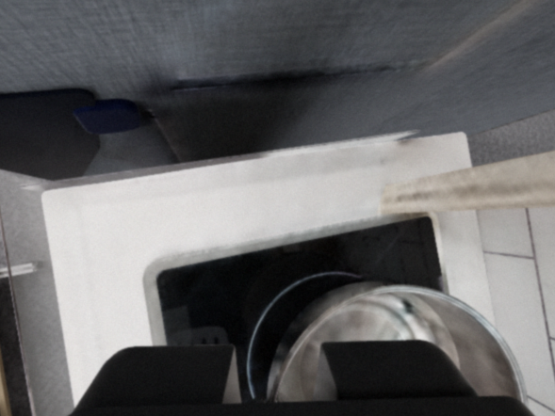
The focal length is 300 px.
viewer distance to the spot at [12, 402] (mm) ... 697
the spot at [460, 182] z-depth (mm) ... 140
nearer of the spot at [210, 185] and the spot at [383, 407] ... spot at [383, 407]
the spot at [23, 69] depth value (mm) ... 180
